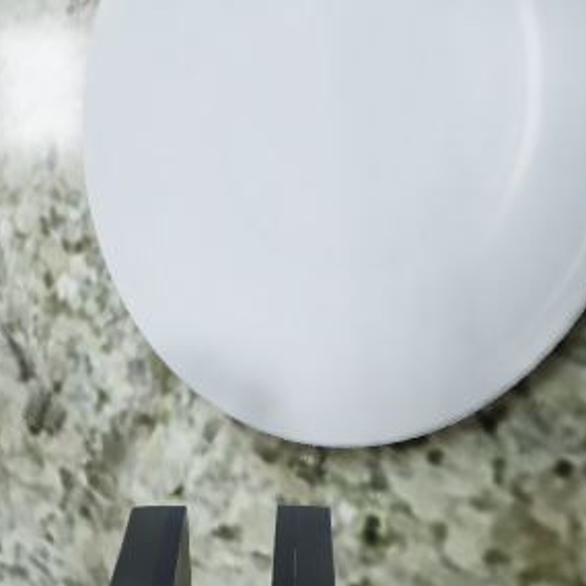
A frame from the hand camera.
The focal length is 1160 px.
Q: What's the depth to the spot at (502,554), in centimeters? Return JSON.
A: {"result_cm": 35.5}
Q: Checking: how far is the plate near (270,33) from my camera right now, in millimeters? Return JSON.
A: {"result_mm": 396}
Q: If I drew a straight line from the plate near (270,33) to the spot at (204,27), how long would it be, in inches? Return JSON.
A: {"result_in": 1.2}
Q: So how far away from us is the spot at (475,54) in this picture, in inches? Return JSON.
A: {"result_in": 13.7}
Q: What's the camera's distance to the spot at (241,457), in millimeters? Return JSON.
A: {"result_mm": 417}
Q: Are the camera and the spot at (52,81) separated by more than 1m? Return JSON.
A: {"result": false}
